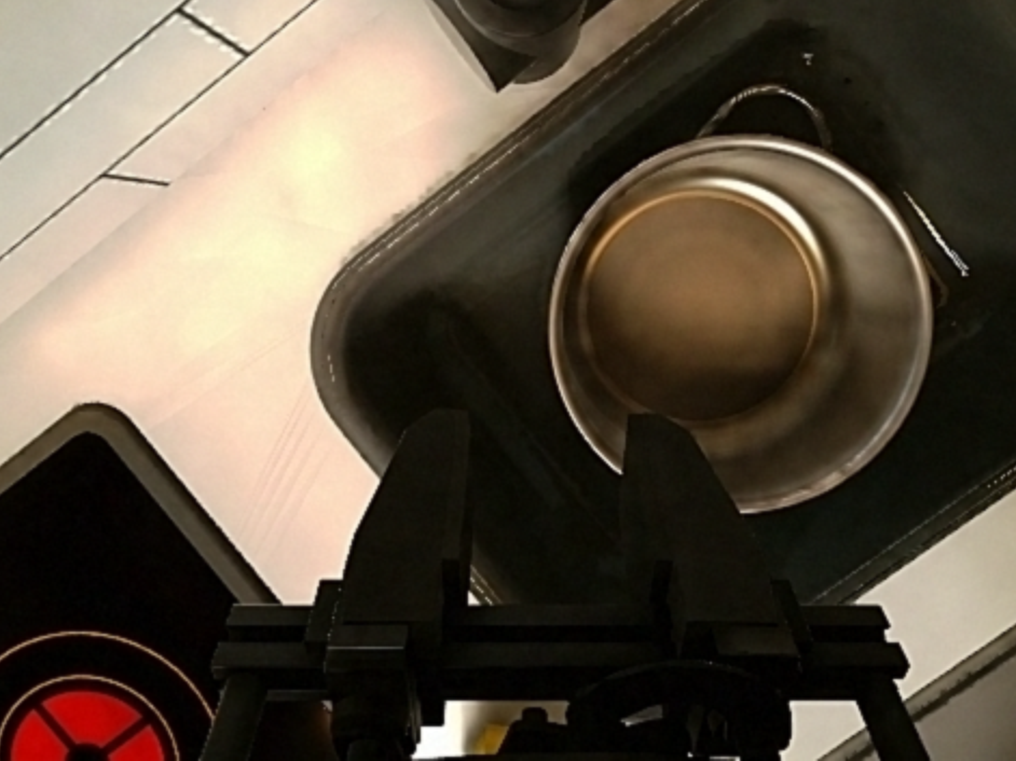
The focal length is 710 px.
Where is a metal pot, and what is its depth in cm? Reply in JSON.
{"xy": [693, 266], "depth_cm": 27.6}
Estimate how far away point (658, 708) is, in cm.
22.5
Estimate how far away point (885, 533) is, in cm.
22.4
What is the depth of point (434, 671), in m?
0.101
